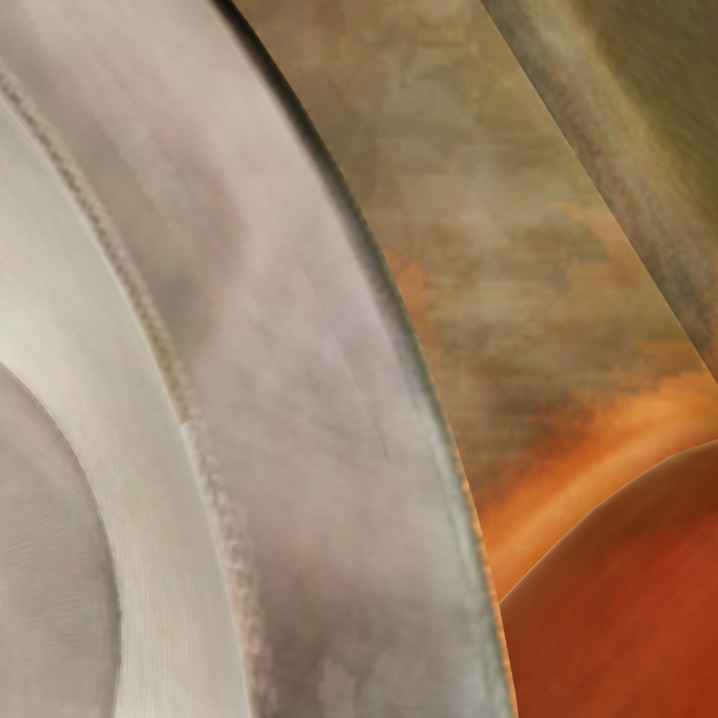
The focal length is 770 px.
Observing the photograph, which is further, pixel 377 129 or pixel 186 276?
pixel 377 129

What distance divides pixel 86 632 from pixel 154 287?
0.123 meters

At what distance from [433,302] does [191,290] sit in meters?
0.121

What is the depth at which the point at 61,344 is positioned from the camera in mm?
157

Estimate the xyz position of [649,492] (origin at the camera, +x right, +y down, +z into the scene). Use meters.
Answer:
(0.057, 0.026, 0.149)

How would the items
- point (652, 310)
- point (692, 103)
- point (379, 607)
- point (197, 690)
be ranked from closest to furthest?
point (379, 607)
point (197, 690)
point (692, 103)
point (652, 310)

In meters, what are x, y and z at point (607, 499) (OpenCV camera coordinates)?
(0.052, 0.029, 0.159)

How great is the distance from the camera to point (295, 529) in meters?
0.068

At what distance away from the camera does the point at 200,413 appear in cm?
7.1

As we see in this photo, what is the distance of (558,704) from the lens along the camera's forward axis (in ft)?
0.427

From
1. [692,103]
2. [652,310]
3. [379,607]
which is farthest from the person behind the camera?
[652,310]

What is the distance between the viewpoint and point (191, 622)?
0.140 metres

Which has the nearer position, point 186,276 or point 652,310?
point 186,276

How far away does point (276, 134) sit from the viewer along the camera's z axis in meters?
0.072

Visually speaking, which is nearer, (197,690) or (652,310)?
(197,690)

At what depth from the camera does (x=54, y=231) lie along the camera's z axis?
117mm

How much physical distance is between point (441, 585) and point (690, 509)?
0.304ft

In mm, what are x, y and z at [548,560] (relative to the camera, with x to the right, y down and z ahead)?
(38, 40, 154)

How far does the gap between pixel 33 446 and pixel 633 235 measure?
0.149m

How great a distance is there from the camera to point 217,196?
0.234 ft

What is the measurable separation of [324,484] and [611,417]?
132 mm

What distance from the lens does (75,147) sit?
7.4 centimetres

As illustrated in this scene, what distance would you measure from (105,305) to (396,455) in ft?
0.223
